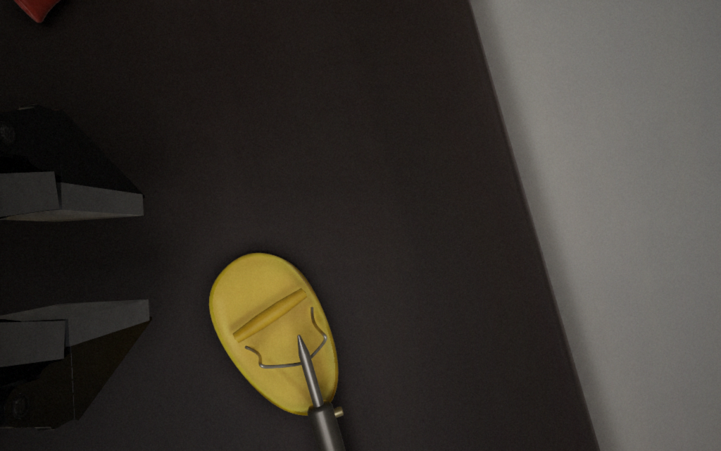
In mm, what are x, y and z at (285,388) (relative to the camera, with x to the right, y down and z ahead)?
(-29, 63, 212)

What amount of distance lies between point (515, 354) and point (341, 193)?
0.342 ft

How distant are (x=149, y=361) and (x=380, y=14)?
172 millimetres

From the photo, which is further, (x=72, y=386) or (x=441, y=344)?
(x=441, y=344)

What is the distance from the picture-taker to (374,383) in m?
0.225

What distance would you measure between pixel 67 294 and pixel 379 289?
0.392 ft

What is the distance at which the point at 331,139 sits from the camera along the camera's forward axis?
0.230 meters

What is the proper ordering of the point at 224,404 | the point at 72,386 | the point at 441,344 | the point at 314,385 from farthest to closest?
1. the point at 441,344
2. the point at 224,404
3. the point at 314,385
4. the point at 72,386

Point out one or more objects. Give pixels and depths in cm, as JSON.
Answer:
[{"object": "soldering iron", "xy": [324, 440], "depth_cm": 18.9}]

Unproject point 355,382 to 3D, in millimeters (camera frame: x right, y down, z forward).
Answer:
(-2, 64, 223)

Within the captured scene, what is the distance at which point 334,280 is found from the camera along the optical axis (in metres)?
0.225

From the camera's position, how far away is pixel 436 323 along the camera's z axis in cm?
23.3

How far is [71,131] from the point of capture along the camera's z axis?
12.5cm

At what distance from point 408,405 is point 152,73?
0.558 feet

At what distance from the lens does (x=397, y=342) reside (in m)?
0.229

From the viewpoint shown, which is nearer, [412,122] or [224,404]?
[224,404]

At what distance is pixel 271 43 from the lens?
0.747 feet

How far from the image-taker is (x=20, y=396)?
0.104m
